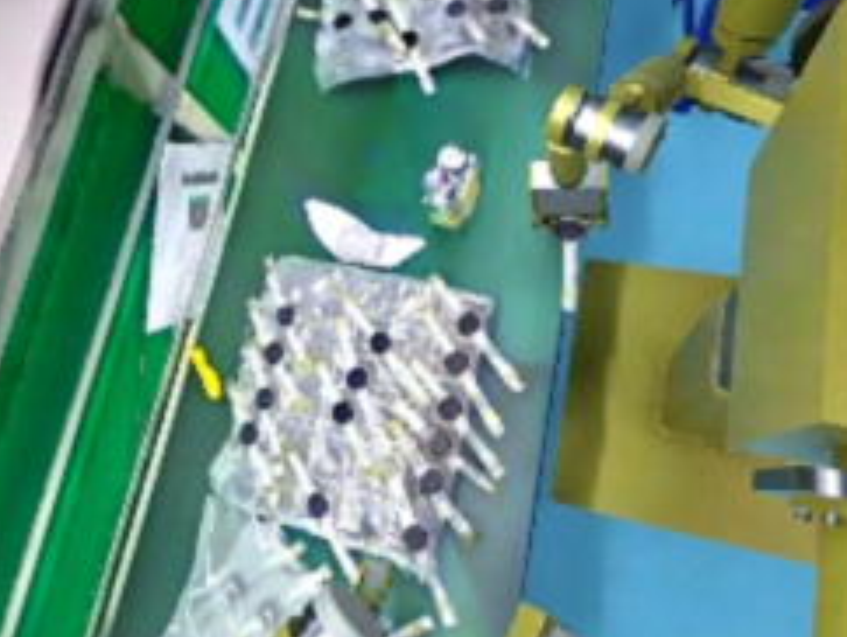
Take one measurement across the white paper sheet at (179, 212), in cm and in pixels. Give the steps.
Actual size ≈ 30.1 cm
Endpoints: (150, 332), (196, 147)
Size in pixels = √((196 - 150)² + (332 - 147)²) = 191 px
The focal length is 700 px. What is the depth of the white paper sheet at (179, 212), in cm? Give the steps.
Depth = focal length · actual size / size in pixels = 700 · 30.1 / 191 = 110.3 cm
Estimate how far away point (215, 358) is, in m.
1.185
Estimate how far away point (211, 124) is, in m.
1.162
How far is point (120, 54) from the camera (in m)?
0.927
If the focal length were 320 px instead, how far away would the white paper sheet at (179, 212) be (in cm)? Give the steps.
Depth = focal length · actual size / size in pixels = 320 · 30.1 / 191 = 50.4 cm
